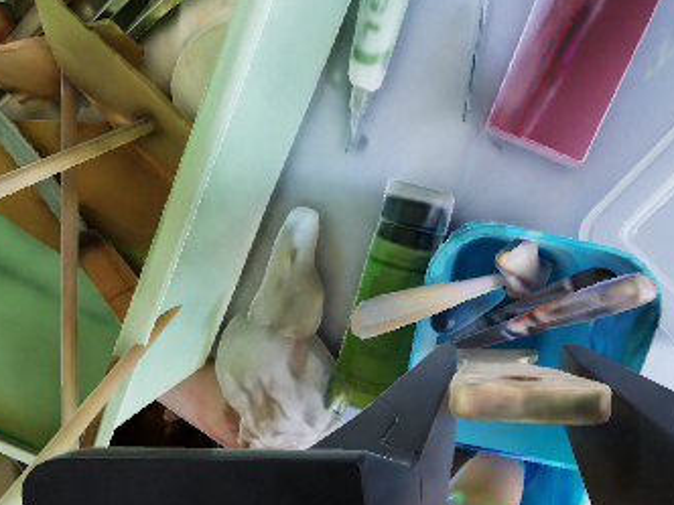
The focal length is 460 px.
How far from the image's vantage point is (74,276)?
255 mm

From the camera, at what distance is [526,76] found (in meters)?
0.240

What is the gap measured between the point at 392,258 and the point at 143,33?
0.185 meters

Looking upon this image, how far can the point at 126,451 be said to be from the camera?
0.123ft

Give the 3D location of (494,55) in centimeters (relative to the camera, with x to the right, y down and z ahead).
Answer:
(9.7, -9.9, 26.9)

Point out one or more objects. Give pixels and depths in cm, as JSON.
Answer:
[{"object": "red packet", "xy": [595, 35], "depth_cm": 23.0}, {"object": "olive-brown pointed strip", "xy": [106, 67], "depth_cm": 29.0}, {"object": "crumpled cloth rag", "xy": [291, 366], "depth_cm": 27.6}]

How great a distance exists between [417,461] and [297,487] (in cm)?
2.3

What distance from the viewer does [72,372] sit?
23.3 cm

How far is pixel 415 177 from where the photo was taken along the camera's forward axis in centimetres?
28.5

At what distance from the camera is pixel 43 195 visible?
0.327m

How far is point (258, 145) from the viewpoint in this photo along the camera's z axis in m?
0.254

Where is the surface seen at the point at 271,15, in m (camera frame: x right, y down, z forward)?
(-0.016, -0.082, 0.210)

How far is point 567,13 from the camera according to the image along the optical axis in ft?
0.766
